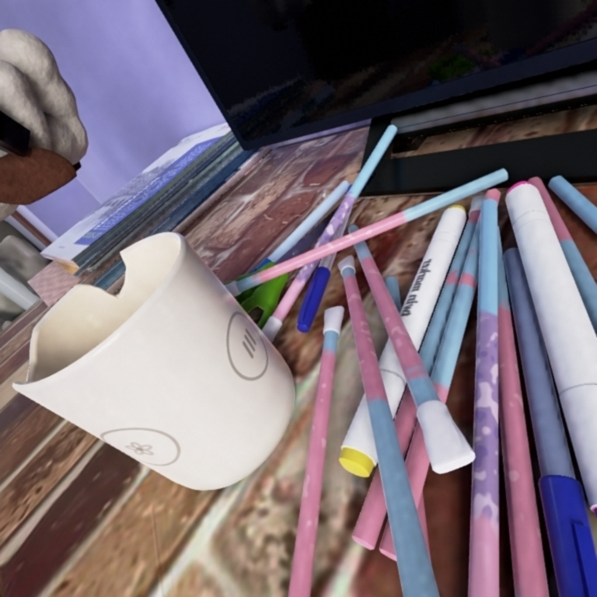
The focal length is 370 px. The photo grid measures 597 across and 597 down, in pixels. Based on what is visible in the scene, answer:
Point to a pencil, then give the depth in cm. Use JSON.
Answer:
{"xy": [486, 465], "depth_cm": 10.7}

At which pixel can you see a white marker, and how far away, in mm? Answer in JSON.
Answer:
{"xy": [575, 331], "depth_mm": 117}

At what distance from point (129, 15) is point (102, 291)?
516mm

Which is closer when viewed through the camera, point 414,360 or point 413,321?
point 414,360

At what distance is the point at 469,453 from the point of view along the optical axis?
89 millimetres

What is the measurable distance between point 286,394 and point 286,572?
63 millimetres

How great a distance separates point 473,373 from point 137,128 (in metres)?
0.77

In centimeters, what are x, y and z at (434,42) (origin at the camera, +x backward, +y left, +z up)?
(-21.6, -8.0, 15.2)

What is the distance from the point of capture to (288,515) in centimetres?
13.7

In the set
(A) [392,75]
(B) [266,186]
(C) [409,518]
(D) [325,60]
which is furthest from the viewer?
(B) [266,186]

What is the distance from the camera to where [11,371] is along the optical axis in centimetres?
39.0

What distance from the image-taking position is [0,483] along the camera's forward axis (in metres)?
0.25

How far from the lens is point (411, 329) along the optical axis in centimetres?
14.7

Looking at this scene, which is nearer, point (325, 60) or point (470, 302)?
point (470, 302)

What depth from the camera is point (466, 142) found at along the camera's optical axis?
0.27 meters

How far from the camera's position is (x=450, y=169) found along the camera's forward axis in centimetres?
23.0

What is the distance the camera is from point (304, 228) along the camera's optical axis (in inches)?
10.88

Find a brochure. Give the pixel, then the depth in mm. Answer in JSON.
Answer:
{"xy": [82, 249], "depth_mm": 385}

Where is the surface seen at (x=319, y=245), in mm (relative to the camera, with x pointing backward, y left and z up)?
(-228, -13, 33)

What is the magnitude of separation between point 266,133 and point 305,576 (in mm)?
355

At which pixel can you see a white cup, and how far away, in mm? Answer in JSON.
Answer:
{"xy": [220, 379], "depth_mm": 132}
